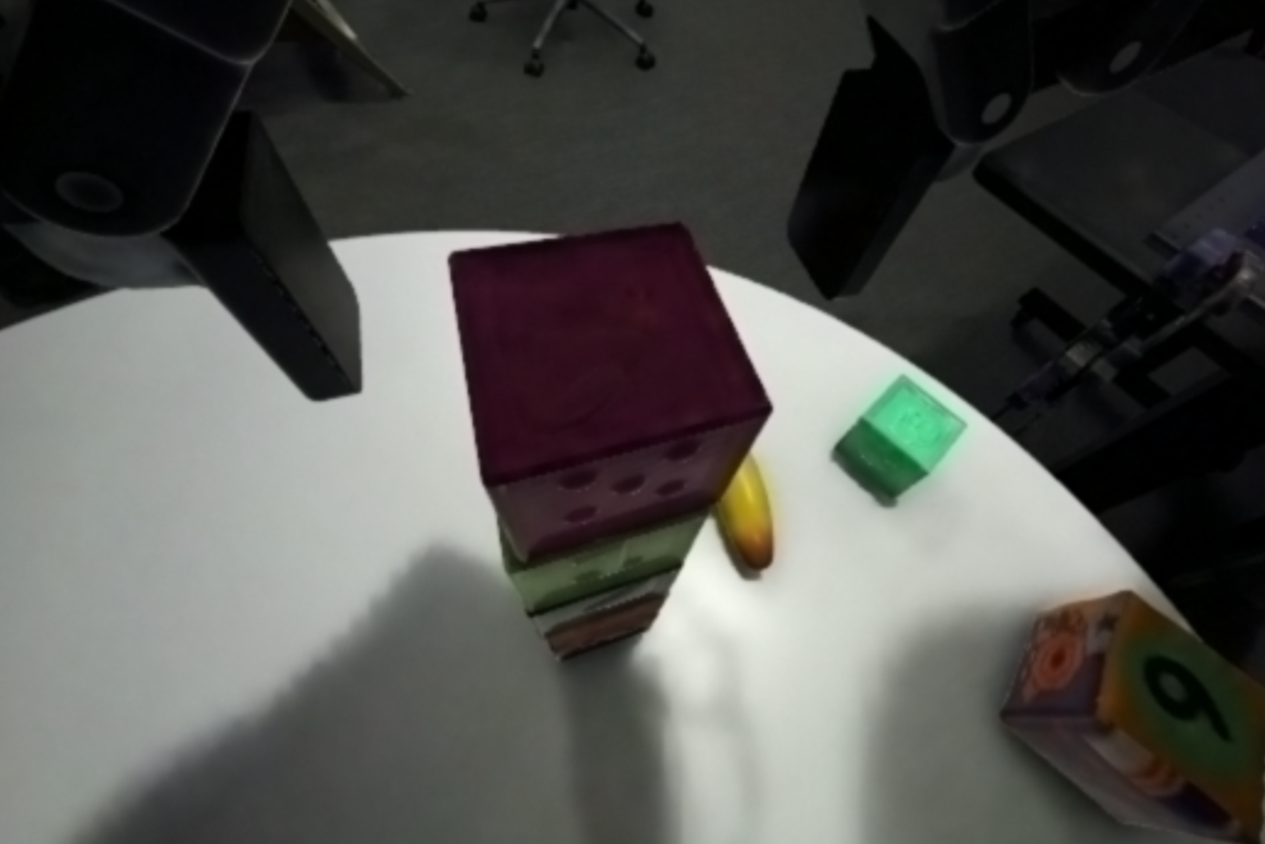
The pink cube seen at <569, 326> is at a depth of 10.9 cm.
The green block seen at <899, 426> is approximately 7.3 cm in width.
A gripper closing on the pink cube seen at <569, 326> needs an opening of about 5.3 cm.
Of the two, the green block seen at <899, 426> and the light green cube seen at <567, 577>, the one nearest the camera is the light green cube.
